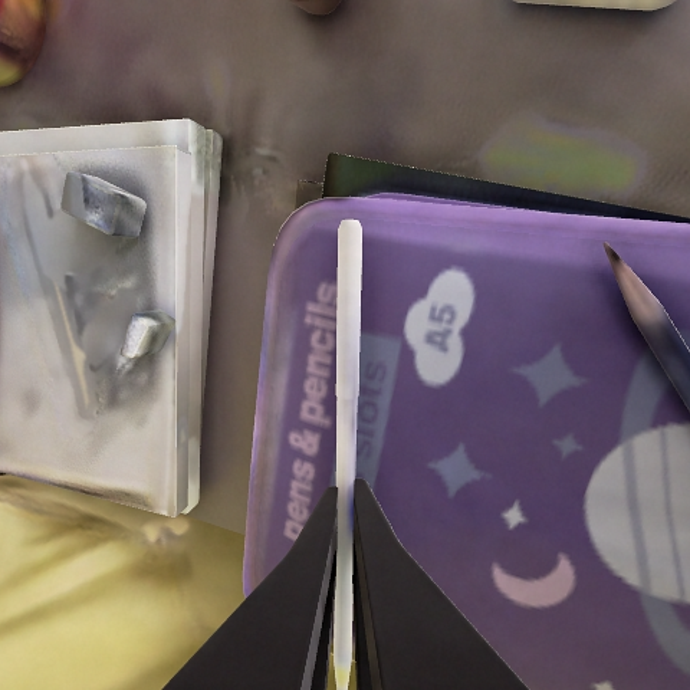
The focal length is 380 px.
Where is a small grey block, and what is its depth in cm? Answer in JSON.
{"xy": [108, 207], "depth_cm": 17.4}
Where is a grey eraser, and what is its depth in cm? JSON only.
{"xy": [154, 332], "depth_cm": 18.5}
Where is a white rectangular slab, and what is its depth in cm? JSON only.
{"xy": [194, 144], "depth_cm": 19.2}
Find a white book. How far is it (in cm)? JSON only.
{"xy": [207, 246], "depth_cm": 21.3}
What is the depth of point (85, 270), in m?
0.204
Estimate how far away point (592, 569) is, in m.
0.117
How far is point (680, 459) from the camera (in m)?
0.110
